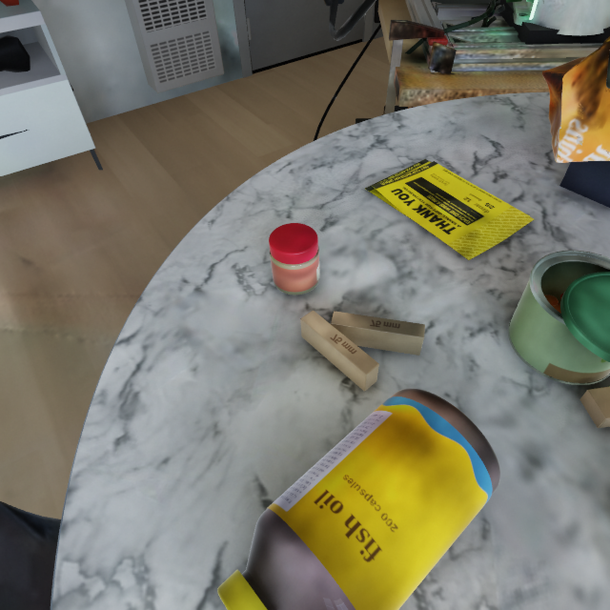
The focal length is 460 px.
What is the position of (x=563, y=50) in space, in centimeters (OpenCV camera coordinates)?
(44.5, -43.9, 78.7)

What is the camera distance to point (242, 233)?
497 mm

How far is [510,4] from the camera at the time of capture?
88.9 centimetres

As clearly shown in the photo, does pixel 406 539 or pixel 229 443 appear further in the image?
pixel 229 443

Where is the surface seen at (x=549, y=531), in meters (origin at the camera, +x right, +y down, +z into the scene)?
(0.154, 0.142, 0.288)

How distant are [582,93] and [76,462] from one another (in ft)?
1.35

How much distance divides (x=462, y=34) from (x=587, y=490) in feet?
2.72

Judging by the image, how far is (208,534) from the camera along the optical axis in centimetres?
29.4

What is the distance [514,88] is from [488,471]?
0.74 metres

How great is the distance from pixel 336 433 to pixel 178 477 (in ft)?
0.38

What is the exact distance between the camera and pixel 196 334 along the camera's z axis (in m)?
0.41

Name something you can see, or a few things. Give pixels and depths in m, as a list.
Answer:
- yellow flat packet (465,211): 0.505 m
- red lidded jar (306,271): 0.409 m

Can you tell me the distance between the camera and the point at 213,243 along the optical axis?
0.49m

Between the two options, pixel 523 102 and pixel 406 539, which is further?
pixel 523 102

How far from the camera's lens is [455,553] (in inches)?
11.07

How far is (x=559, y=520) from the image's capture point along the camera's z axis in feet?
0.96

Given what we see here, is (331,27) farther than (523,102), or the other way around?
(523,102)

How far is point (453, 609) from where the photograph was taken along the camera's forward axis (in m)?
0.26
